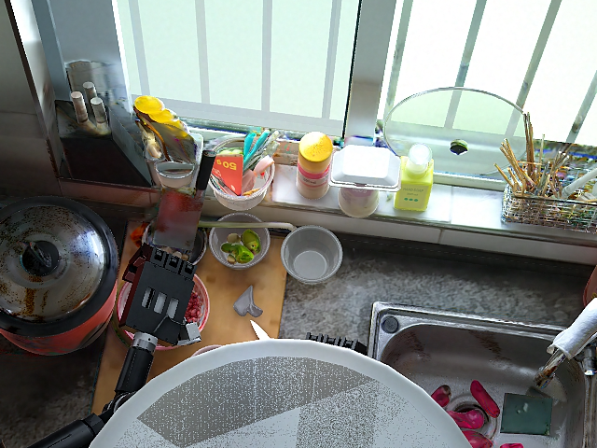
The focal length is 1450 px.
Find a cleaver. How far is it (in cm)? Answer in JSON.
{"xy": [174, 222], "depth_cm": 290.4}
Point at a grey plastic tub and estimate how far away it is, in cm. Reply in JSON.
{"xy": [319, 258], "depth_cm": 298.3}
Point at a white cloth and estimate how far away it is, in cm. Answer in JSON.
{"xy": [568, 345], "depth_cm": 252.6}
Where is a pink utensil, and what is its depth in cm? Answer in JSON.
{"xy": [257, 171], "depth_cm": 282.5}
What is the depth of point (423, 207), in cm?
287.3
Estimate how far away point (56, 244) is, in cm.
272.6
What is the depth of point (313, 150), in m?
2.746
